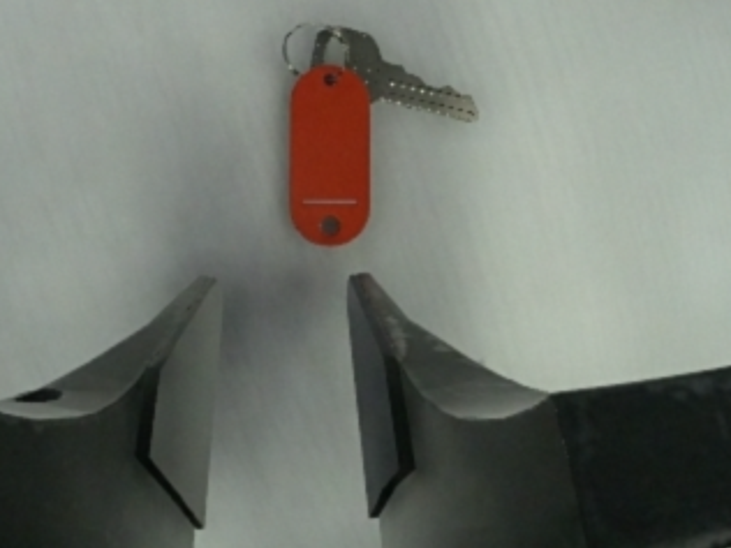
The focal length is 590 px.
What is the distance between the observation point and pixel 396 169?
0.164 meters

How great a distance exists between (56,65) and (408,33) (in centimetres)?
10.4

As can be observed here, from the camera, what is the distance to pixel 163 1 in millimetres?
150

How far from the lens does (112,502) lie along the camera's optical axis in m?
0.069

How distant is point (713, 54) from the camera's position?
167 millimetres

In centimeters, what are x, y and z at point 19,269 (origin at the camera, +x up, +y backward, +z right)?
(0.0, -15.9, -10.5)

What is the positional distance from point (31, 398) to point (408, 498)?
58 millimetres

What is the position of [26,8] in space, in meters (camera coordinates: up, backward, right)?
(0.080, -0.146, -0.102)

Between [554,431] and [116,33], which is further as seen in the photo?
[116,33]

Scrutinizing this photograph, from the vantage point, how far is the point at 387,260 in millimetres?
168

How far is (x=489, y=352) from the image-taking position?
17.5 centimetres

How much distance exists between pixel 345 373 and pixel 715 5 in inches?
6.84

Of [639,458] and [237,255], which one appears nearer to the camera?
[639,458]

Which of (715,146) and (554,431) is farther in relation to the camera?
(715,146)

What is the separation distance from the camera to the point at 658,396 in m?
0.037

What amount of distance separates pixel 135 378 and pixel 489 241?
0.114m

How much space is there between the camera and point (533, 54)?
6.38 inches

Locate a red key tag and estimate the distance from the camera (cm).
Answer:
(345, 146), 15.7 cm
